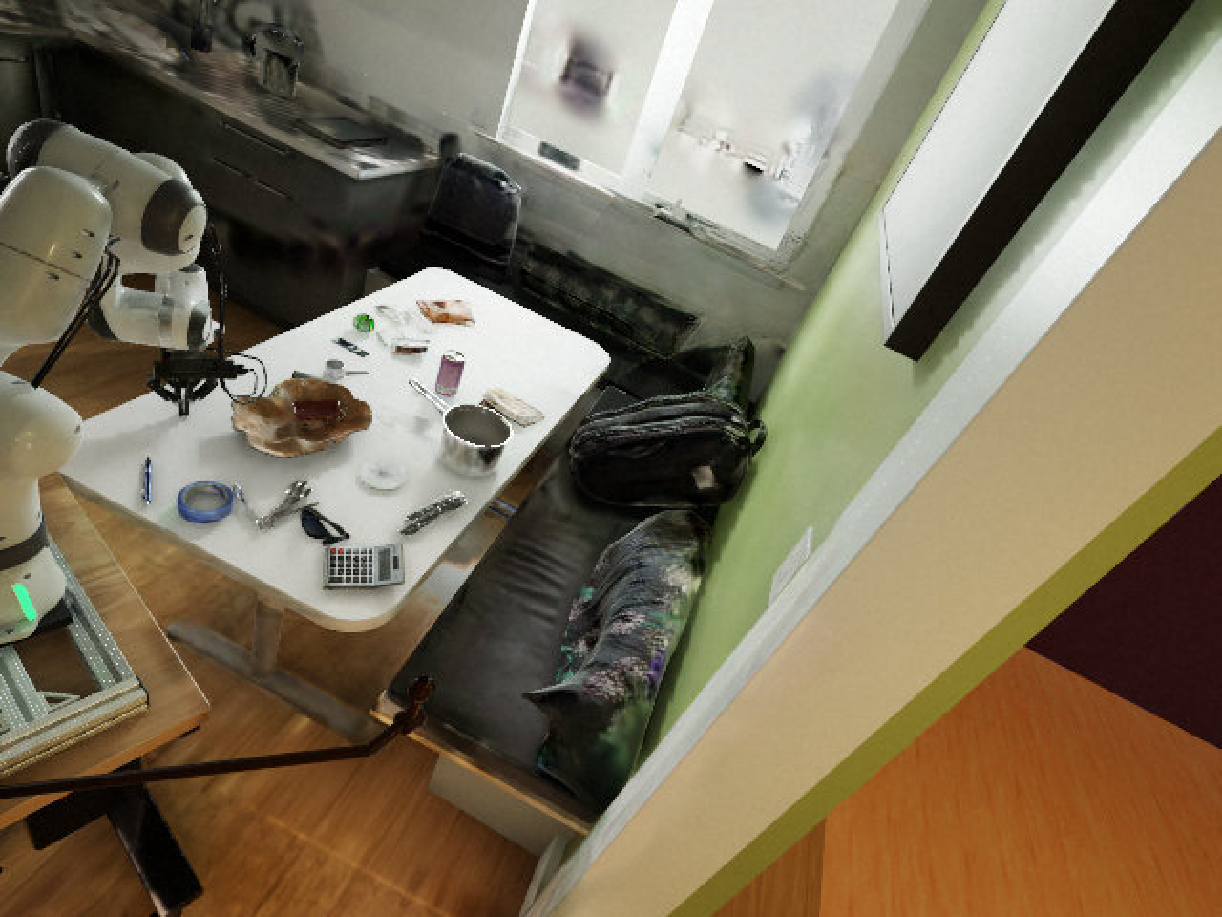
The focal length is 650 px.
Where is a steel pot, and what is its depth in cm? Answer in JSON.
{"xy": [484, 438], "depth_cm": 172.0}
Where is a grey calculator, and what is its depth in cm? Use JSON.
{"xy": [358, 564], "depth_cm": 126.7}
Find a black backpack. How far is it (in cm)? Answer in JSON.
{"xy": [690, 459], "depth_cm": 186.7}
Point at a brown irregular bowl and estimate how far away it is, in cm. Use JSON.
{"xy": [273, 438], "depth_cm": 144.7}
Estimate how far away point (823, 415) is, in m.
1.39
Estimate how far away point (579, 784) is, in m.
1.26
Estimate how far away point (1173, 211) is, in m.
0.44
